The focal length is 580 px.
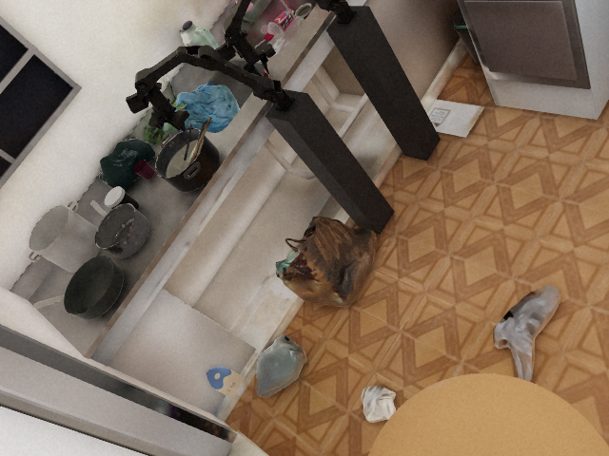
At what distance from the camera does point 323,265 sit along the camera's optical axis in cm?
256.7

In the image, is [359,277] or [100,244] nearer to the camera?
[100,244]

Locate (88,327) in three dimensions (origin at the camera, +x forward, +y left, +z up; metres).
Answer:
(2.170, 0.813, -0.373)

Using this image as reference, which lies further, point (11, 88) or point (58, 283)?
point (58, 283)

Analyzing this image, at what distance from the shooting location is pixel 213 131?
257.6 cm

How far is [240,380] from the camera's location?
2.671m

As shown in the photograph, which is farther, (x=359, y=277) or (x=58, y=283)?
(x=359, y=277)

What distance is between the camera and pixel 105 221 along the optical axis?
233.7 cm

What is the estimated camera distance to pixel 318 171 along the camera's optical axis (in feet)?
8.266

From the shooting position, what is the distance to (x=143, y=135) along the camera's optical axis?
103.72 inches

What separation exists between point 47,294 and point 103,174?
559 millimetres

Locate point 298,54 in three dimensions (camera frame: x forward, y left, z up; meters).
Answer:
(2.403, 0.026, 0.722)

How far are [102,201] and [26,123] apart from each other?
46.7 centimetres

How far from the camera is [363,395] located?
2346 millimetres

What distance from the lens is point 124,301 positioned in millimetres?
2138

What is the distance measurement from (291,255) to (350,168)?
49.6cm

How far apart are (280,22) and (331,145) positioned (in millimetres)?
760
